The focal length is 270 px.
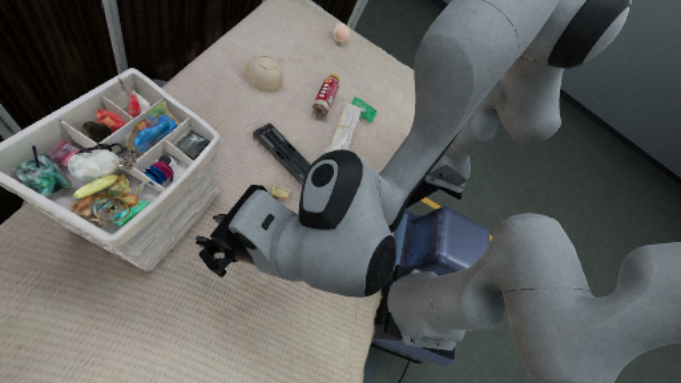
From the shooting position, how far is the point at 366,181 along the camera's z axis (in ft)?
1.040

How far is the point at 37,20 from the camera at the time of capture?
0.738 meters

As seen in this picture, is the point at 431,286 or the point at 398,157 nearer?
the point at 398,157

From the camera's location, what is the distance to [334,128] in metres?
0.839

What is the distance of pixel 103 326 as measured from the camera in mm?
445

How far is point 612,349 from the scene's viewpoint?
0.320 m

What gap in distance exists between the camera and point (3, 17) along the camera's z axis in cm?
65.2

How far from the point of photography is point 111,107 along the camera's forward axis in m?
0.377

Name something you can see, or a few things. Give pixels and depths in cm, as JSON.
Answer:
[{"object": "white organizer", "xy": [153, 225], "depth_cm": 40.5}, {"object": "red bottle", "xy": [319, 107], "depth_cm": 79.4}, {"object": "black folded laptop stand", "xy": [291, 166], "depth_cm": 69.5}]

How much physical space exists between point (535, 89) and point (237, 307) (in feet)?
2.511

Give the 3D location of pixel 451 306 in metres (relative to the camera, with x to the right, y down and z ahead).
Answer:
(0.210, 0.218, 0.502)

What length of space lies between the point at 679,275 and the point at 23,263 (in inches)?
36.01

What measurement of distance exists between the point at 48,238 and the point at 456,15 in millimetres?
718

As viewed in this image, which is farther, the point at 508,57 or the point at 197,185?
the point at 197,185

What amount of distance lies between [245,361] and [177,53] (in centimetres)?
133.4

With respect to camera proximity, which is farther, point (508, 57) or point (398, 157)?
point (398, 157)

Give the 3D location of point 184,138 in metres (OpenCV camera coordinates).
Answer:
(-0.252, -0.085, 0.427)

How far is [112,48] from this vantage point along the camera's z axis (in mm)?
1116
